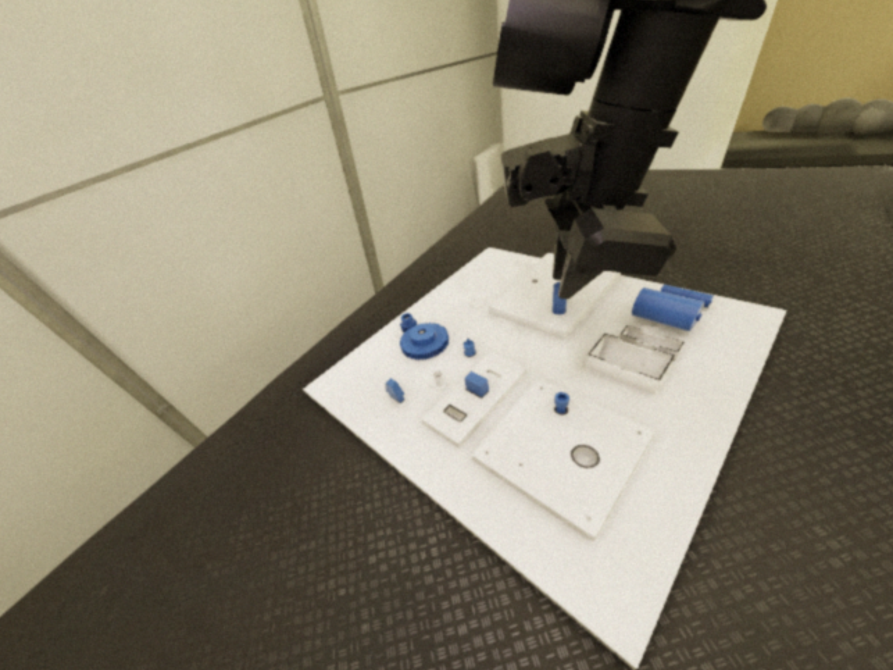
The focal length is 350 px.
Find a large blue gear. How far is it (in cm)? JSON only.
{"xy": [439, 334], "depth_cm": 43.5}
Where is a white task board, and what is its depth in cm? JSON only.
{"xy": [558, 523], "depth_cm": 26.1}
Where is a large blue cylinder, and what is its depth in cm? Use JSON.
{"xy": [677, 314], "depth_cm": 36.0}
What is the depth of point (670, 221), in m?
0.552
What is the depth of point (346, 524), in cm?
30.1
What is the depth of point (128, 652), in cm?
26.3
